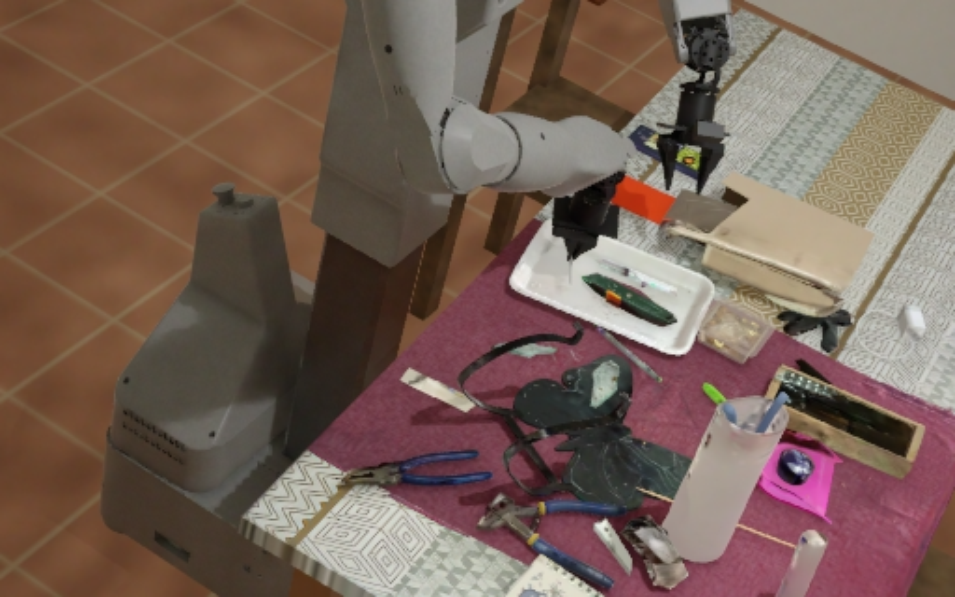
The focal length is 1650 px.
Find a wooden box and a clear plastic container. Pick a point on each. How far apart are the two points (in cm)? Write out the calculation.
Wooden box: at (855, 450), depth ≈ 243.2 cm
Clear plastic container: at (735, 355), depth ≈ 254.8 cm
Gap in the image plane ≈ 20.8 cm
Depth gap = 254.8 - 243.2 = 11.6 cm
Straight-line distance = √(gap in the image plane² + depth gap²) = √(20.8² + 11.6²) = 23.8 cm
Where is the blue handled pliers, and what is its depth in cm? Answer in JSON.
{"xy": [498, 515], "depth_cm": 218.9}
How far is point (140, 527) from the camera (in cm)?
285.9
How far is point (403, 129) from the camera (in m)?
2.009
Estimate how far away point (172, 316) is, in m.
2.783
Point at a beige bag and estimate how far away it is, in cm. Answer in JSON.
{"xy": [802, 265], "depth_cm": 267.9}
